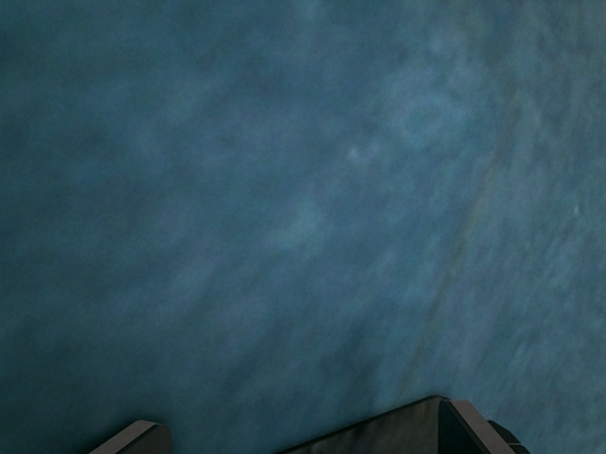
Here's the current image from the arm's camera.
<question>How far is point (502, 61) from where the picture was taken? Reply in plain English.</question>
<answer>From the viewpoint of this photo, point (502, 61) is 19.4 cm away.</answer>
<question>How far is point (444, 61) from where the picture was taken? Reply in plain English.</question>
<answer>From the viewpoint of this photo, point (444, 61) is 17.0 cm away.</answer>
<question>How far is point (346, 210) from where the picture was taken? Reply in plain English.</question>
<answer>From the viewpoint of this photo, point (346, 210) is 13.9 cm away.</answer>
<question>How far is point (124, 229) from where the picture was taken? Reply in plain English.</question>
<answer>From the viewpoint of this photo, point (124, 229) is 10.0 cm away.</answer>
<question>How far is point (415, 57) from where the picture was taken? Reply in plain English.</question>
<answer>From the viewpoint of this photo, point (415, 57) is 15.9 cm away.</answer>
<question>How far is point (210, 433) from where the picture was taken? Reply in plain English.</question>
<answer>From the viewpoint of this photo, point (210, 433) is 11.0 cm away.</answer>
